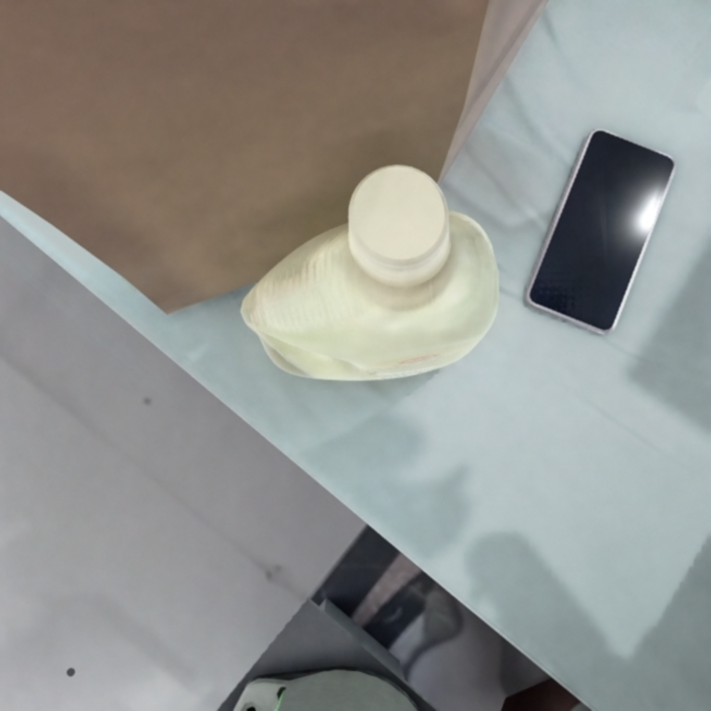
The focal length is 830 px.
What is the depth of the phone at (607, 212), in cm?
71.8
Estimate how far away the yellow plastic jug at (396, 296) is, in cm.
51.5
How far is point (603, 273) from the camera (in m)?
0.695
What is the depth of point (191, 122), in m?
0.371
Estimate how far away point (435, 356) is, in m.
0.542
